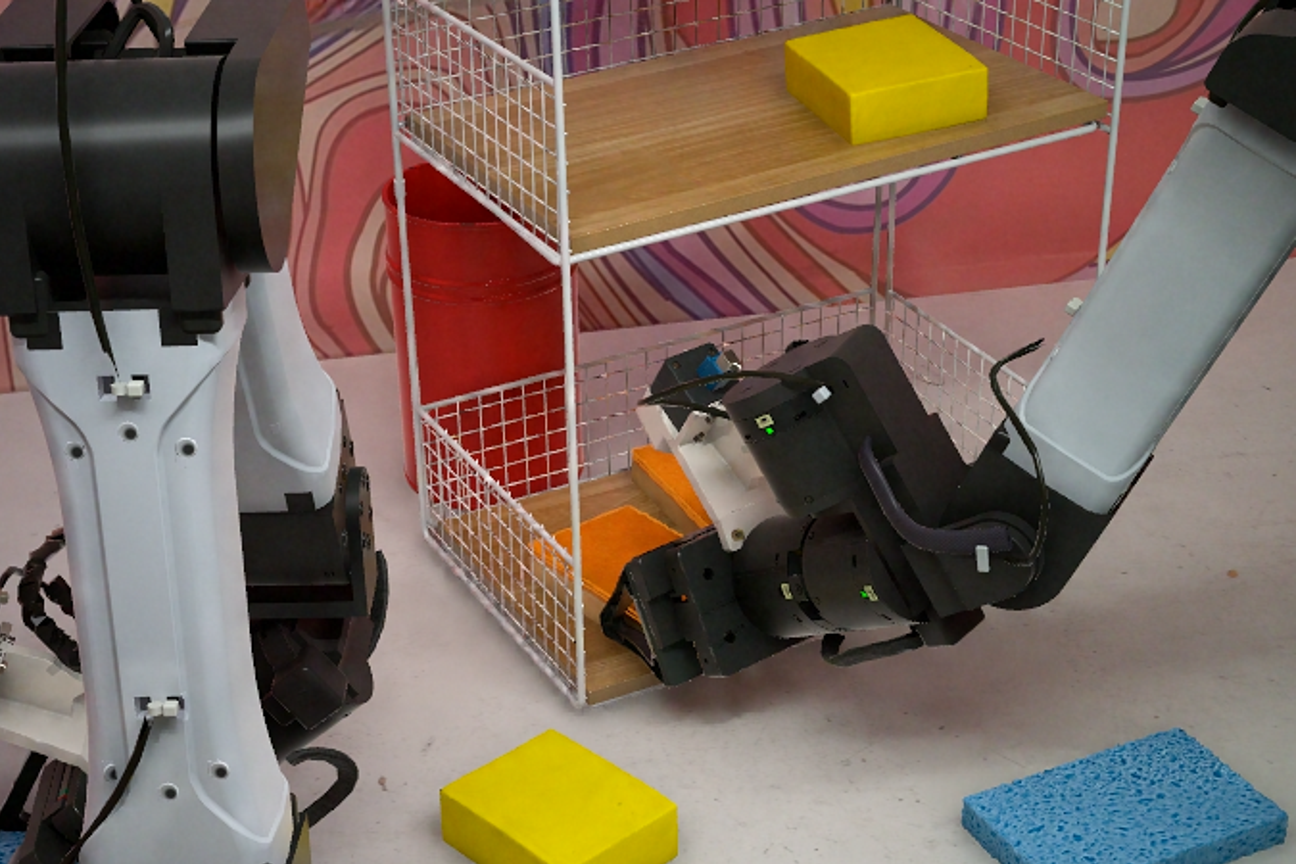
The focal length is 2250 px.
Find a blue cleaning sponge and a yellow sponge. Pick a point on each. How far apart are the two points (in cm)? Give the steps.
Blue cleaning sponge: pixel (1139, 843), depth ≈ 96.8 cm
Yellow sponge: pixel (905, 54), depth ≈ 106.8 cm
Gap in the image plane ≈ 37.2 cm
Depth gap = 106.8 - 96.8 = 10.0 cm
Distance = √(gap in the image plane² + depth gap²) = √(37.2² + 10.0²) = 38.5 cm
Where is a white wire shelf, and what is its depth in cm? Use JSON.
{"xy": [684, 118], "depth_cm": 109.2}
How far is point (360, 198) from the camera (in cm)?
144.4
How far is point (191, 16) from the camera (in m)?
1.37
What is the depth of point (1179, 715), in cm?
107.6
